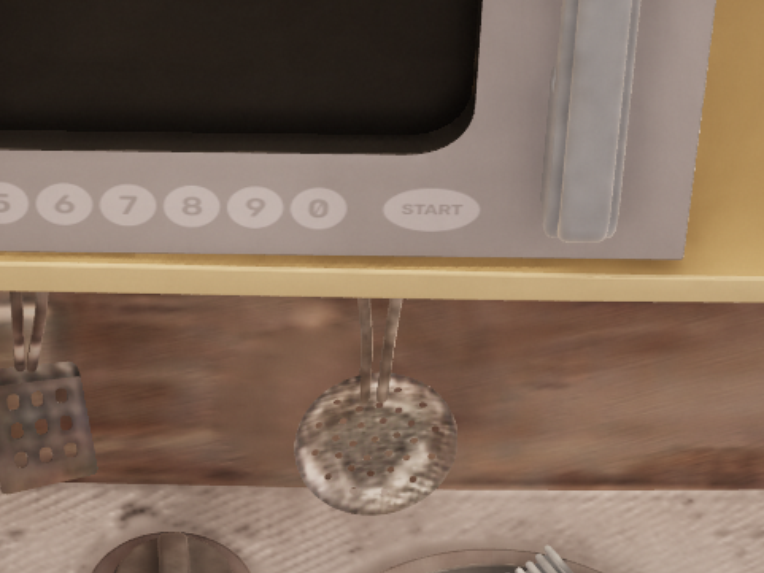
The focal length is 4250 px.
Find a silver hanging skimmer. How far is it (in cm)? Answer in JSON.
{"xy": [367, 491], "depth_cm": 128.9}
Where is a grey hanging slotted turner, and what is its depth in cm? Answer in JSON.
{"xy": [13, 480], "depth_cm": 128.9}
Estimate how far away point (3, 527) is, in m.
1.354
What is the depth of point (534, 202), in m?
1.085
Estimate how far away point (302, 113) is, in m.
1.070
